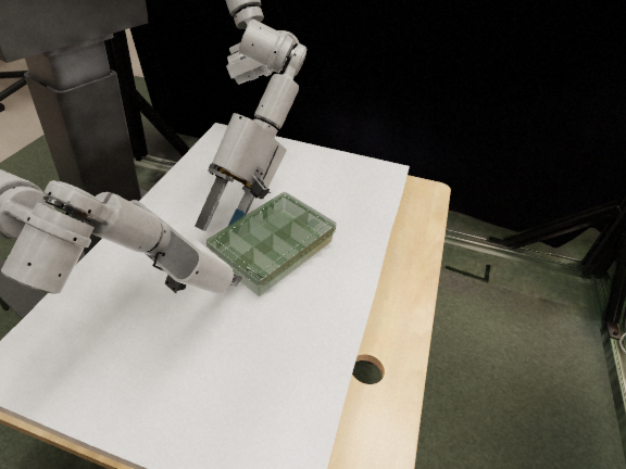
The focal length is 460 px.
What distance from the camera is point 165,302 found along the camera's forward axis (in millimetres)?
729

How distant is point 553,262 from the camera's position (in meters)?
1.854

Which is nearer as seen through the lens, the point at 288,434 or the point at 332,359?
the point at 288,434

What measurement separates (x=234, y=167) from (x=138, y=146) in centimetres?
158.6

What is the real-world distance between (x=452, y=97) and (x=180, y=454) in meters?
1.616

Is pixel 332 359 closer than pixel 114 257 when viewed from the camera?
Yes

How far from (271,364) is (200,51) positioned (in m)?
1.757

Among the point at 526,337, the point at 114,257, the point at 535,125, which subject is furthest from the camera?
the point at 535,125

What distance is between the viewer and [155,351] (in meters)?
0.661

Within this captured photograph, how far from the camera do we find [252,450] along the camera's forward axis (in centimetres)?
57.1

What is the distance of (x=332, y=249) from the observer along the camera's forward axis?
2.819ft

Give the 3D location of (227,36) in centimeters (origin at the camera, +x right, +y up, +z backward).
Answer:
(-36.4, 84.2, -193.3)

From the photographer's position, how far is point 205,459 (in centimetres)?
55.6

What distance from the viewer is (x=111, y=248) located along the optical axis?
0.807m

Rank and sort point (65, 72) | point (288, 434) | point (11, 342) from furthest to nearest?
point (65, 72)
point (11, 342)
point (288, 434)

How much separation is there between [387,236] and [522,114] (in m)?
1.159

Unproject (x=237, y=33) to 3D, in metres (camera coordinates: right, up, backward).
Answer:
(-0.312, 0.829, -1.875)

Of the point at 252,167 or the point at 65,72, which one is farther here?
the point at 65,72

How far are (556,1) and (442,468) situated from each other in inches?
57.55

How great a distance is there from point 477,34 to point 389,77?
355 millimetres

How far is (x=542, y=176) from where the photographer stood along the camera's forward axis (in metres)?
1.877

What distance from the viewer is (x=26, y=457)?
3.834ft

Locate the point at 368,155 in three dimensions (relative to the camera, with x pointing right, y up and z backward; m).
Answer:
(0.258, 0.368, -2.172)
